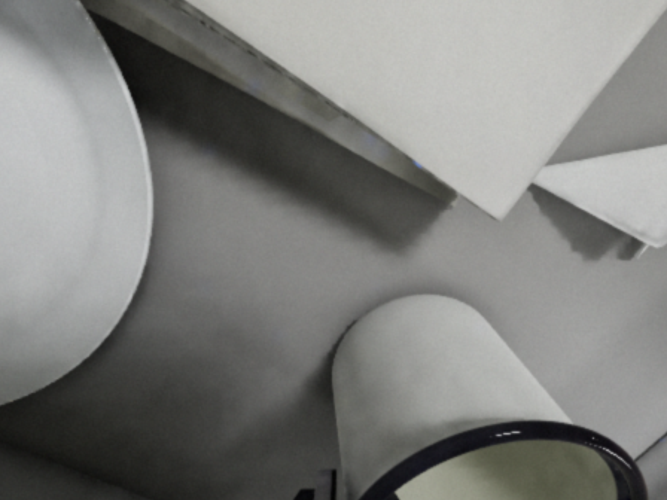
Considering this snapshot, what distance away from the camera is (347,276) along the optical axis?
6.40 inches

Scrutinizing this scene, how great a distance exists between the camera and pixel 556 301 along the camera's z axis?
177 mm

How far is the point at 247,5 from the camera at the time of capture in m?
0.08

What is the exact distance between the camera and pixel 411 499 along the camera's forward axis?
16.0 cm

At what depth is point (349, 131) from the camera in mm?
137

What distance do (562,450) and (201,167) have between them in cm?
16.7

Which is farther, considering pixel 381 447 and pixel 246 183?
pixel 246 183

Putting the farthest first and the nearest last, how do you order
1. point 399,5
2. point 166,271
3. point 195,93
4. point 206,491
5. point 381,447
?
point 206,491 → point 166,271 → point 195,93 → point 381,447 → point 399,5

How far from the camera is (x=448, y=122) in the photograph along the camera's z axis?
0.10m

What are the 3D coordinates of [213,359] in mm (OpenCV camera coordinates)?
(-54, 49, 172)

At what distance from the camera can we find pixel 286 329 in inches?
6.67

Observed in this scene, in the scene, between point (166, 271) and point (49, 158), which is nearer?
point (49, 158)

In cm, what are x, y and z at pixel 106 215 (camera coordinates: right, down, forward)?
(-8.2, -1.3, 13.6)

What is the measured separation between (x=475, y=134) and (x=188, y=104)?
0.324 ft

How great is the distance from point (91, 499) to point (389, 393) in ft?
0.53

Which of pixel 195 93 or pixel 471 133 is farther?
pixel 195 93

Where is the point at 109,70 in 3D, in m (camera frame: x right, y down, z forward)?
(-0.067, -0.054, 0.110)

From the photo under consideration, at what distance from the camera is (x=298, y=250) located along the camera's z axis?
0.16 m

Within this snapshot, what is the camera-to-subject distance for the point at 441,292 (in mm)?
170

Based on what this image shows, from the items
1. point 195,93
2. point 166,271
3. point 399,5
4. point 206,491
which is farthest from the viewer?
point 206,491

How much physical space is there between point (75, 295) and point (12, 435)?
87 mm

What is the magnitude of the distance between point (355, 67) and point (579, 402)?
0.21 meters

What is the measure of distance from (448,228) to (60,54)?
0.15 meters
